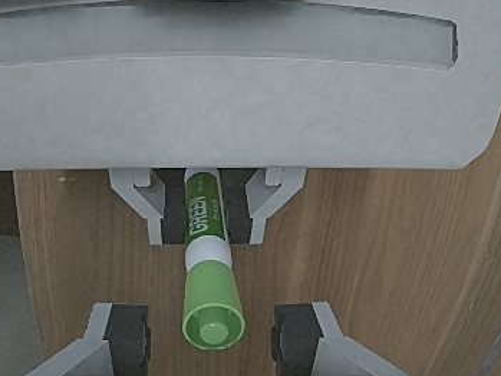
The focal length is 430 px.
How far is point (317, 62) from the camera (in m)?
0.107
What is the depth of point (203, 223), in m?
0.156
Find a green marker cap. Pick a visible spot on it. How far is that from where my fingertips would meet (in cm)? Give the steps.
Where the fingertips would meet: at (211, 320), depth ≈ 11.8 cm
Green marker cap: at (208, 303), depth ≈ 11.0 cm
Ahead = object depth - fingertip depth = 11.0 - 11.8 = -0.8 cm
Right of the fingertips ≈ -0.1 cm
Down from the fingertips ≈ -0.7 cm
Distance = sqrt(ahead^2 + right^2 + down^2) = sqrt((-0.8)^2 + (-0.1)^2 + (-0.7)^2) = 1.1 cm
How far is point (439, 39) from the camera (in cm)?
10.3
